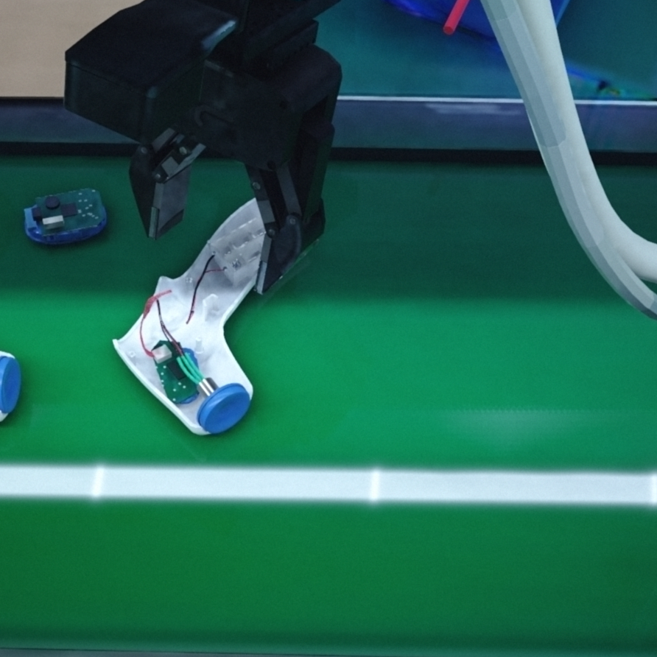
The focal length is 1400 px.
<question>Estimate depth: the hose at <578, 214>.</question>
<answer>0.320 meters.</answer>
<question>What depth would a depth sensor at the camera report for the point at <331, 46>?</question>
<answer>0.886 meters.</answer>
<question>Order the point at <37, 328> and the point at <565, 213> by distance to the camera: which is closest?</question>
<answer>The point at <565, 213>.</answer>
<question>distance camera the point at <443, 241></question>
<answer>0.817 meters.</answer>
